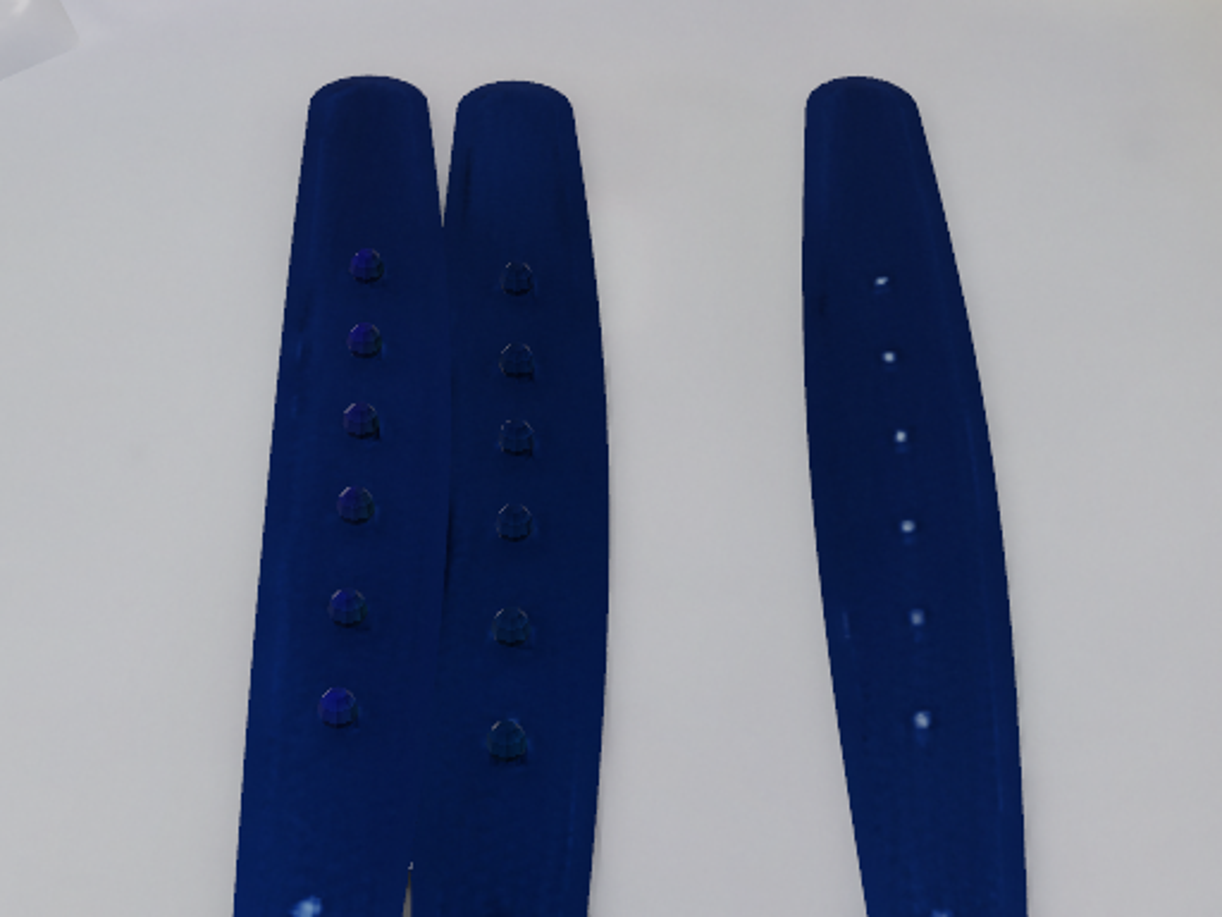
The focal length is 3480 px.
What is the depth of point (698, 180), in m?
0.99
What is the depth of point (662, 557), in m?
0.84
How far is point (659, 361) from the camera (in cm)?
91.1
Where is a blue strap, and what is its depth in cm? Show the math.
Position in the image: (889, 622)
Edges: (811, 510), (997, 489)
Size in the image = sqrt((997 - 811)**2 + (510 - 489)**2) = 187 px
True size ~ 4.8 cm
Depth = focal length * true size / size in the image = 3480 * 4.8 / 187 = 89.3 cm
